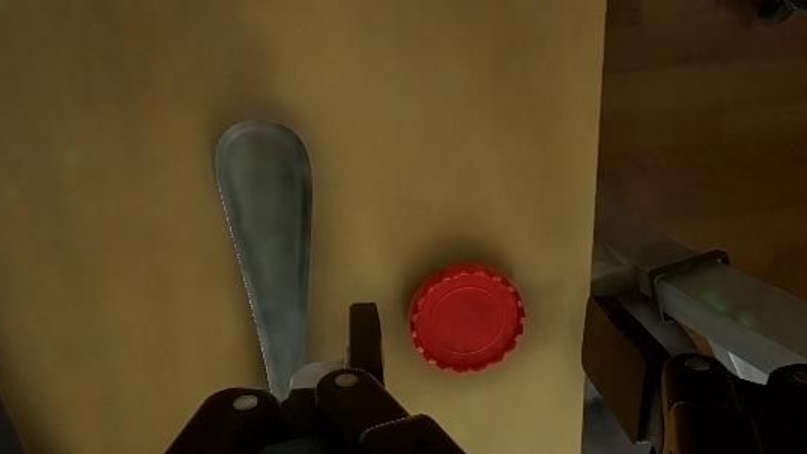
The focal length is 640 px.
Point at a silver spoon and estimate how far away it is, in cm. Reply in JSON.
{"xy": [280, 170], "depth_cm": 15.8}
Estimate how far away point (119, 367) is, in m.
0.18
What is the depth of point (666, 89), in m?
0.91
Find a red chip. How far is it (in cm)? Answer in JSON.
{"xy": [459, 313], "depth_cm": 17.6}
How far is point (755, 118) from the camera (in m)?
0.94
